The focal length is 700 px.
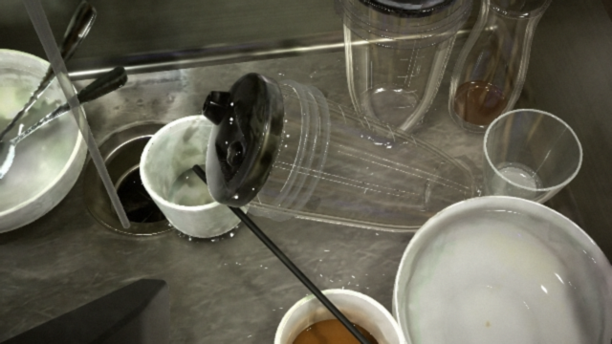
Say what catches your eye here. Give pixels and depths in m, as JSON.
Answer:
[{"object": "small glass", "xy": [525, 136], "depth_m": 0.591}, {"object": "black chopstick", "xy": [356, 334], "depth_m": 0.477}, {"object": "clear blender jar", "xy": [396, 182], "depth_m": 0.511}, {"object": "metal spoon", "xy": [77, 20], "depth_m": 0.588}]

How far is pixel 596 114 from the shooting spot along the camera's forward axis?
55.1 centimetres

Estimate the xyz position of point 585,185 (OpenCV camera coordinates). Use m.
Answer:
(0.229, 0.011, 0.576)

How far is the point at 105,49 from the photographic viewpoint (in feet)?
2.151

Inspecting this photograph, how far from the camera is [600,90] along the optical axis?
543 mm

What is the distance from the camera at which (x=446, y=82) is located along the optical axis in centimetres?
67.7

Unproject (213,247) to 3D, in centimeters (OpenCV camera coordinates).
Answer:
(-7.8, 6.4, 59.6)

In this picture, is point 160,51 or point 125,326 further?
point 160,51

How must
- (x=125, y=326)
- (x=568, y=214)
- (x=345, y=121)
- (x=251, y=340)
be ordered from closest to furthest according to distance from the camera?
1. (x=125, y=326)
2. (x=345, y=121)
3. (x=251, y=340)
4. (x=568, y=214)

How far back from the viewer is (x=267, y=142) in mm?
456

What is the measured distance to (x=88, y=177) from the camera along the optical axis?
0.629 meters

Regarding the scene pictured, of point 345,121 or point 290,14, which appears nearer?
point 345,121

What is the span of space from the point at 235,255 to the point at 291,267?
101 millimetres

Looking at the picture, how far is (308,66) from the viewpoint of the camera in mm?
682

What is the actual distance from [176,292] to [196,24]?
0.808 ft

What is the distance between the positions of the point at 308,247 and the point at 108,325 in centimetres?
51.3

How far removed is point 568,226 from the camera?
0.529 m
